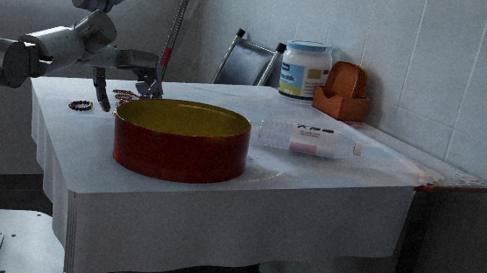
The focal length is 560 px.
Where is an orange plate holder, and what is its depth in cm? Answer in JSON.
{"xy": [342, 111], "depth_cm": 159.1}
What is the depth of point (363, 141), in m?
1.428
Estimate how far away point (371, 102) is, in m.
1.608
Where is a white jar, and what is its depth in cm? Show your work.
Pixel: (299, 66)
Endpoints: (301, 103), (308, 53)
Span in pixels = √((308 − 301)² + (103 − 53)²) = 50 px
Real span ≈ 15.3 cm
Depth = focal length × real span ÷ span in pixels = 560 × 15.3 ÷ 50 = 171.4 cm
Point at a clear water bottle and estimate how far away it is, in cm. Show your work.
Pixel: (291, 139)
Endpoints: (258, 130), (354, 148)
Span in pixels = √((354 − 258)² + (148 − 130)²) = 98 px
Real span ≈ 21.2 cm
Depth = focal length × real span ÷ span in pixels = 560 × 21.2 ÷ 98 = 121.1 cm
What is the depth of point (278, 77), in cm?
212.7
